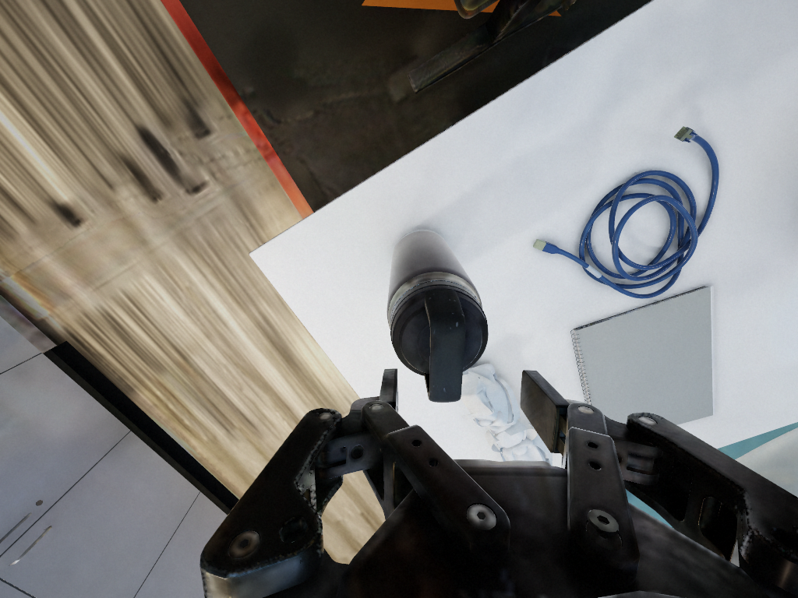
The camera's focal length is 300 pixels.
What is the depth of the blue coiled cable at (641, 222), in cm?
42.7
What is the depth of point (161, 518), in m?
1.35
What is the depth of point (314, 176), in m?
1.07
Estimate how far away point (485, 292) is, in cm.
47.1
